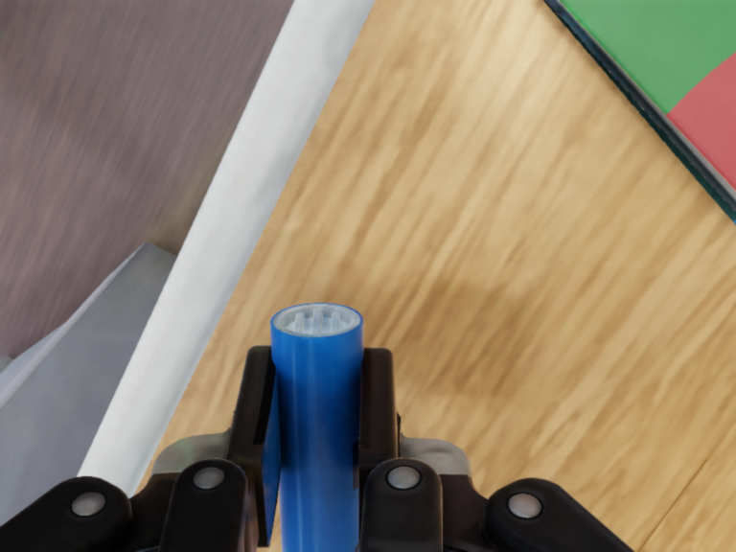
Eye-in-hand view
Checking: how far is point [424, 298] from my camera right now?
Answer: 22.7 centimeters
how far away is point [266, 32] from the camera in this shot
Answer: 91.5 centimeters
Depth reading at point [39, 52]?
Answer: 92.7 centimeters
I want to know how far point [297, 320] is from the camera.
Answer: 17.4 centimeters
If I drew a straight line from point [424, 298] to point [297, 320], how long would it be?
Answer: 6.0 centimeters
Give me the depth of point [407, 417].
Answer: 23.9 centimeters
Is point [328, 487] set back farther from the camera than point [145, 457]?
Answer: no
